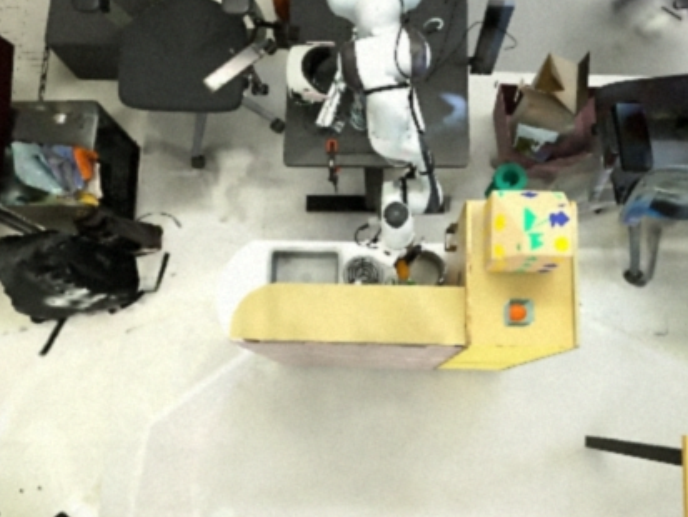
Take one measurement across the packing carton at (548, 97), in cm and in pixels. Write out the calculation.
Real size ≈ 26.6 cm
Opposite edges: (548, 53), (548, 131)
Size in the image = 131 - 53 = 78 px
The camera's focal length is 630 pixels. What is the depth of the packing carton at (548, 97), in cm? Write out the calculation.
Distance from the camera = focal length · real size / size in the image = 630 · 26.6 / 78 = 214.8 cm
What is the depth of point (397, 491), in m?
2.524
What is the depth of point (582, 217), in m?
2.669
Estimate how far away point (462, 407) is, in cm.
256.5
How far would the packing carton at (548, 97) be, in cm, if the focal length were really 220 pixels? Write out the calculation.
Distance from the camera = focal length · real size / size in the image = 220 · 26.6 / 78 = 75.0 cm
